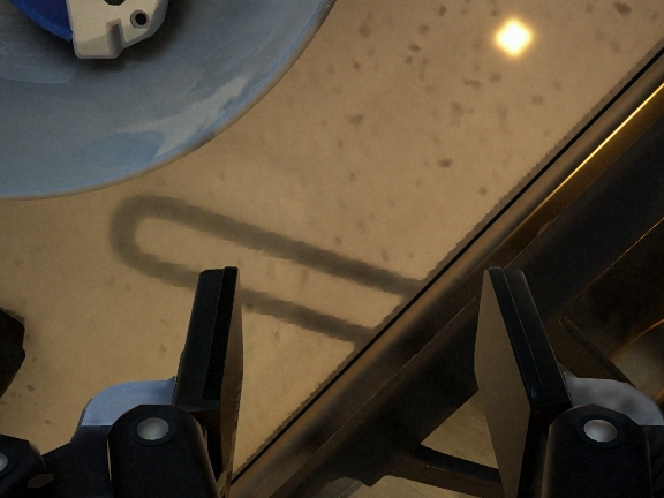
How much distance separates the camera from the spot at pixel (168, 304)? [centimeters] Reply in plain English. The depth is 35.6 cm.
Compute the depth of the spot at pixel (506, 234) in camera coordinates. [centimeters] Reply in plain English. It's roughly 32.1 cm from the lens.
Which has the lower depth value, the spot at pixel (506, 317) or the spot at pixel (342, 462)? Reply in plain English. The spot at pixel (506, 317) is closest.
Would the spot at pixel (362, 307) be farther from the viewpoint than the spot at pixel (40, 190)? Yes.
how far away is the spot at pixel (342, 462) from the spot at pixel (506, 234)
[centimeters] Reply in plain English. Straight line: 9.8 cm.
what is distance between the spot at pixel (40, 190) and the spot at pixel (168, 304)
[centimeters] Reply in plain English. That's roughly 15.0 cm.
